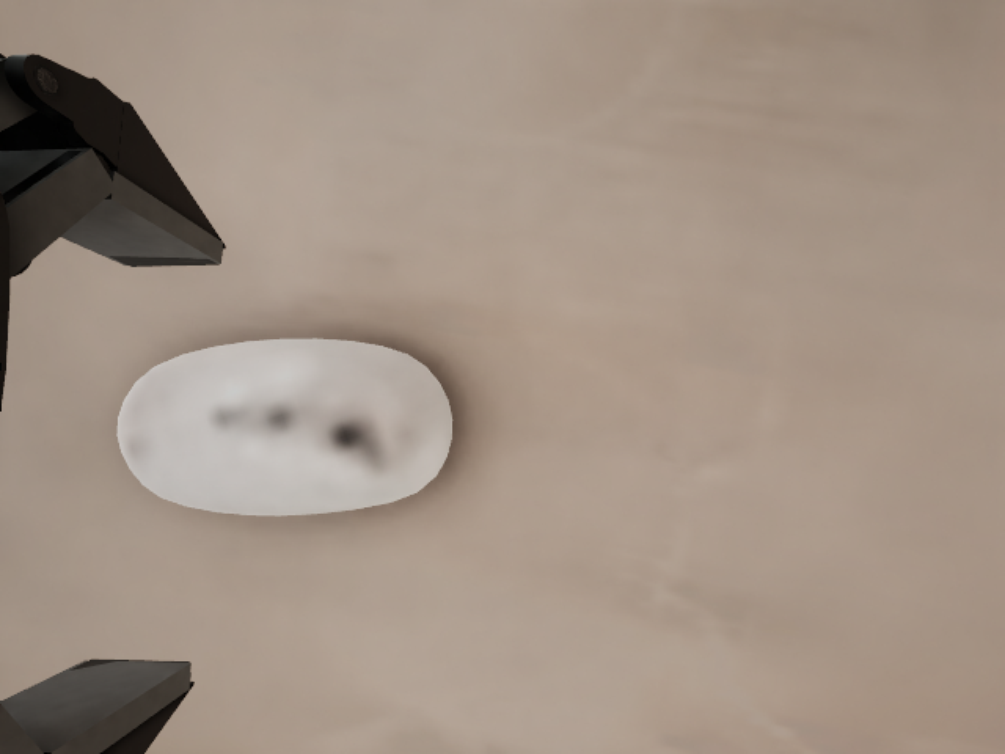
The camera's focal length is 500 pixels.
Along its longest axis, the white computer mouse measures 4.4 inches.
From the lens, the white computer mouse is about 6.4 inches away.
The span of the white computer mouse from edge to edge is 2.3 inches.
